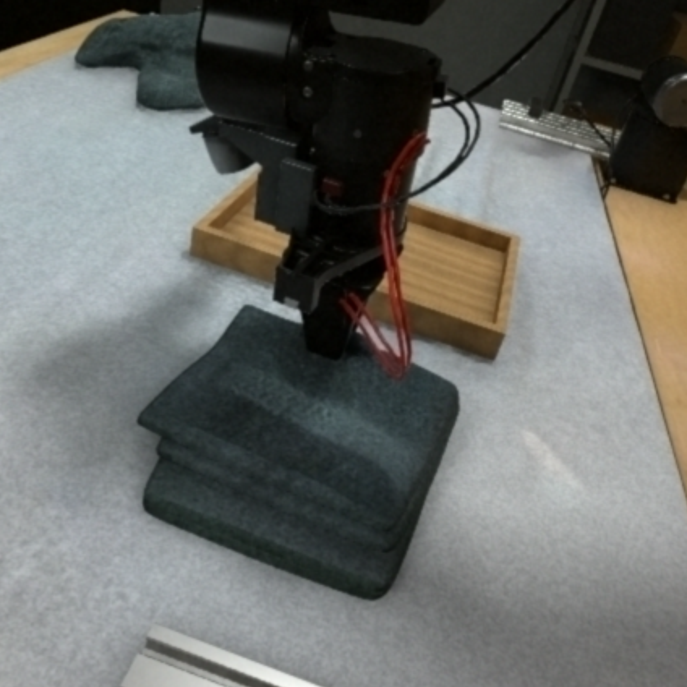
I'd like the distance from the camera to the wooden tray wall at column 436, row 324.
(A) 49 cm (B) 9 cm (C) 27 cm (D) 15 cm
A

How far do you reckon the folded dark green towel at column 349, row 448 is from the wooden tray wall at column 436, row 324?
(A) 15 cm (B) 45 cm (C) 26 cm (D) 8 cm
A

Tell me how far it is between the spot at pixel column 551, row 260 and the spot at pixel column 558, row 329.
(A) 4 cm (B) 3 cm (C) 7 cm (D) 12 cm
D

Looking at this photo, is the folded dark green towel at column 349, row 448 or the spot at pixel column 263, row 23 farther from where the picture was taken?
(A) the spot at pixel column 263, row 23 (B) the folded dark green towel at column 349, row 448
B

The spot at pixel column 349, row 331: more than 26 cm from the lens or not?
(A) No (B) Yes
B

Let me know whether the spot at pixel column 558, row 329 is farther from the camera than 30 cm.
(A) Yes (B) No
A

what's the real distance the spot at pixel column 263, row 23 to the spot at pixel column 579, row 130
(A) 20 cm (B) 143 cm (C) 74 cm (D) 38 cm
C

